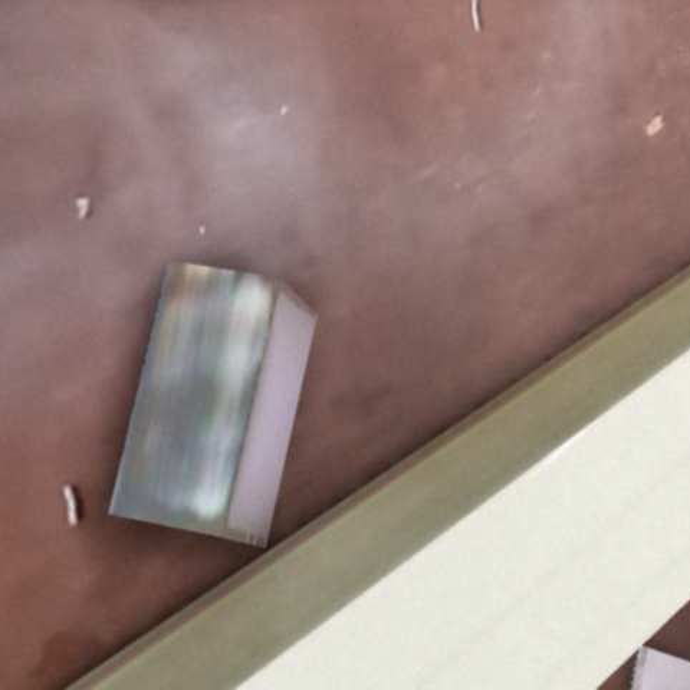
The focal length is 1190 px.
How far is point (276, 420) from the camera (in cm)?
27.0
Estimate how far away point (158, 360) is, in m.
0.258
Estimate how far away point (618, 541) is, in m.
0.299
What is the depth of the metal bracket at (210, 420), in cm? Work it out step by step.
Real span ≈ 5.6 cm
Endpoints: (186, 530), (244, 272)
Span in pixels = √((244 - 186)² + (530 - 272)²) = 264 px
Distance = focal length · real span / span in pixels = 1190 · 5.6 / 264 = 25.2 cm
